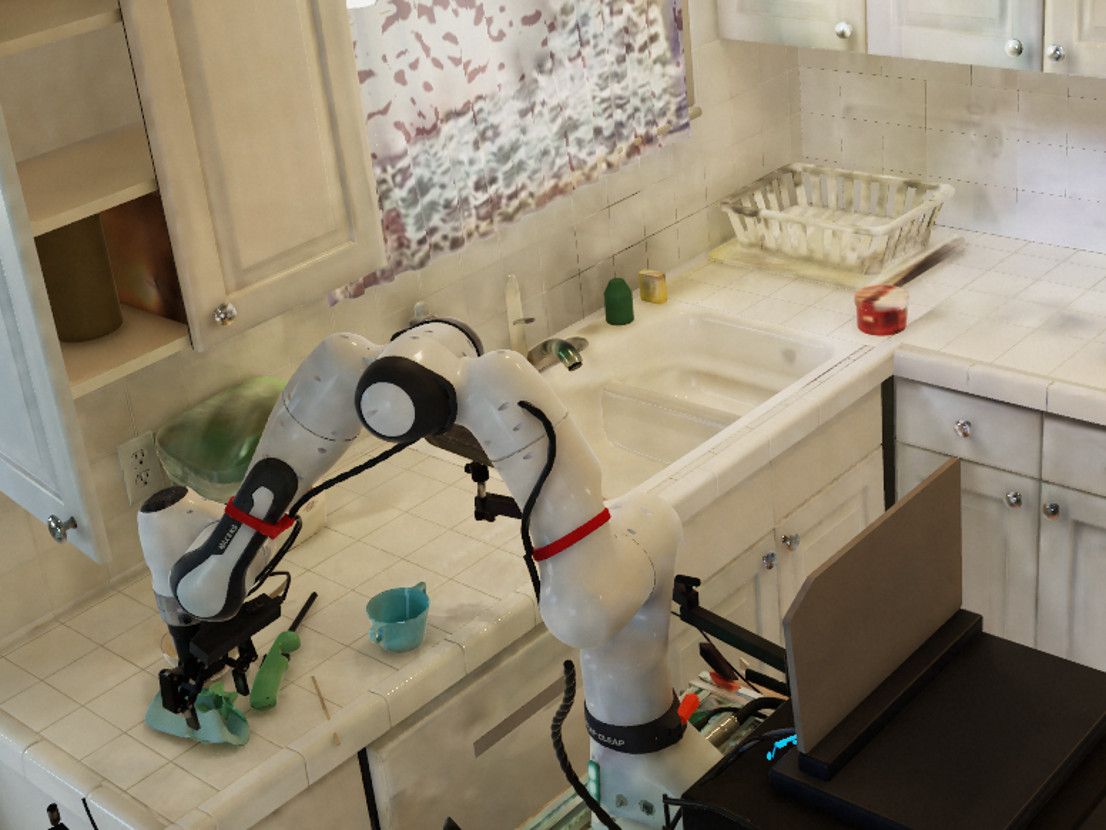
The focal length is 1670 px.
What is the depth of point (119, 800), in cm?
226.7
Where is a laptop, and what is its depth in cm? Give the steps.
Location: (1014, 723)
Edges: (818, 566), (1029, 821)
Span in pixels = sqrt((1029 - 818)^2 + (821 - 566)^2) = 331 px
Real span ≈ 33.8 cm
Depth = focal length * real span / span in pixels = 1670 * 33.8 / 331 = 170.5 cm
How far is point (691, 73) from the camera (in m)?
3.589
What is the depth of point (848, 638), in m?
1.847
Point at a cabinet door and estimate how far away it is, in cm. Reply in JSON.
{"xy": [247, 79], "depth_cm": 238.1}
